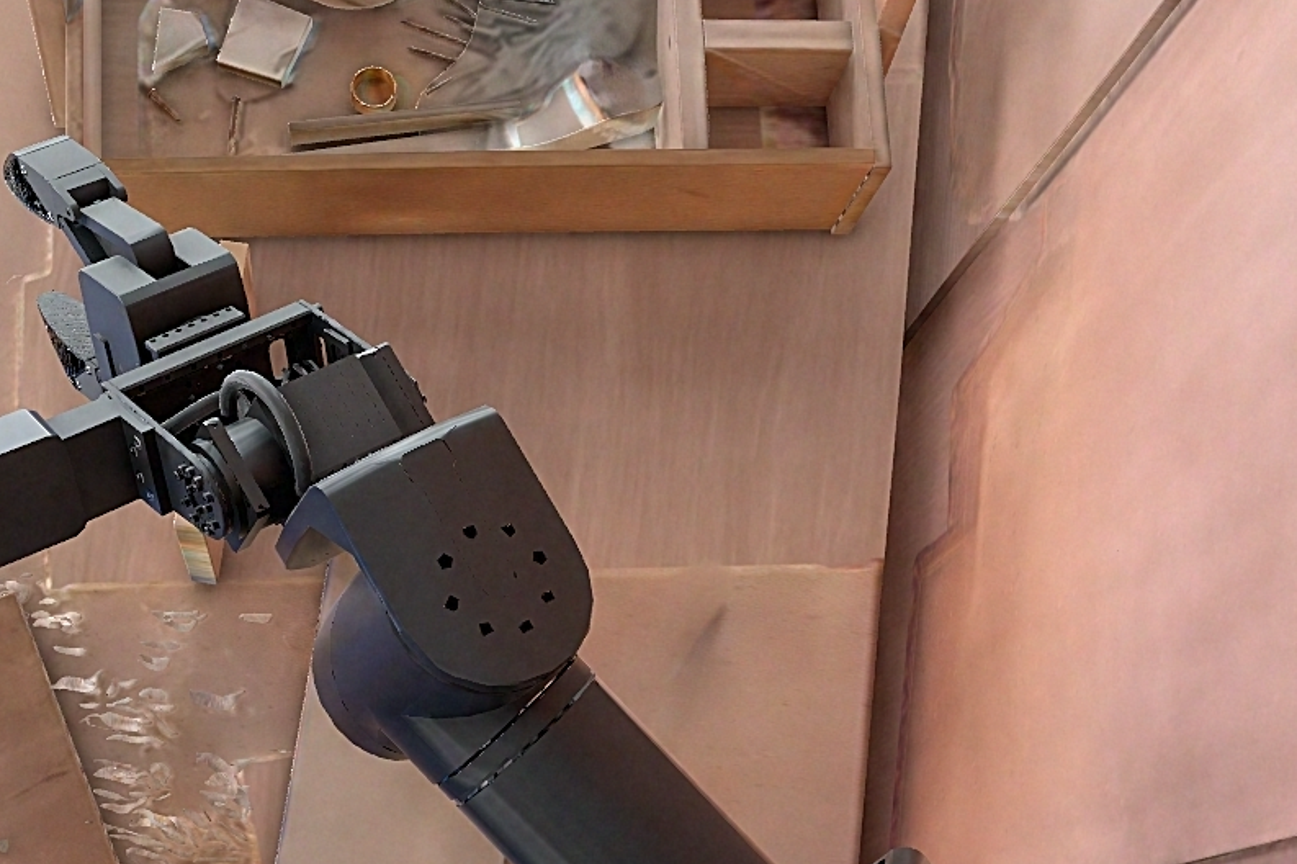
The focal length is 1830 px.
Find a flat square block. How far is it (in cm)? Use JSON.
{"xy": [259, 41], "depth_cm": 112.3}
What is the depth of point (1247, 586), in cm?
68.6
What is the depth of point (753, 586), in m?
1.092
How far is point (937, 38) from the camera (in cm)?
124.6
